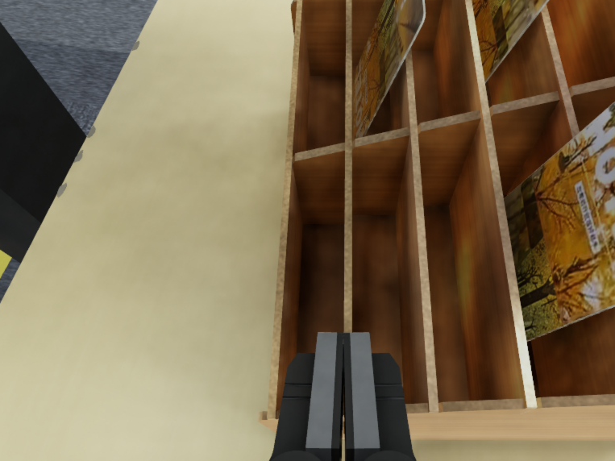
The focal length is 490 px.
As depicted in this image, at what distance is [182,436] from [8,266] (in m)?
1.067

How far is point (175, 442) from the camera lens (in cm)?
22.9

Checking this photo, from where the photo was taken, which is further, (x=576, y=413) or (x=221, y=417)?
(x=221, y=417)

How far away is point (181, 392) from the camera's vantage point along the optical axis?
239 millimetres

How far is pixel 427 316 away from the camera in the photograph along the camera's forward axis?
0.472 feet

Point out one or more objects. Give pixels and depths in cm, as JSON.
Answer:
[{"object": "card", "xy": [612, 244], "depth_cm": 12.4}]

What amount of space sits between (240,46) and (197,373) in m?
0.222

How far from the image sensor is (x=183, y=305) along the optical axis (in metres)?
0.260

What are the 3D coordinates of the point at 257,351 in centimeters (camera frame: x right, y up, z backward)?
(-2.5, -6.1, -24.5)

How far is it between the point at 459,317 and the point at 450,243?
34 mm

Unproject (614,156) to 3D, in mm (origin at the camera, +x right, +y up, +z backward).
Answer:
(84, 20, -127)

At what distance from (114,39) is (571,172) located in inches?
59.77

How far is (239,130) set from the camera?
1.019 feet

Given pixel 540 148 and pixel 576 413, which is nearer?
pixel 576 413

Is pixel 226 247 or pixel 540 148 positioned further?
pixel 226 247

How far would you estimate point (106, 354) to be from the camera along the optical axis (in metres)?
0.251

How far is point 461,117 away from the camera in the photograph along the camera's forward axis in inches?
6.72

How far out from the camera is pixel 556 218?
0.483ft
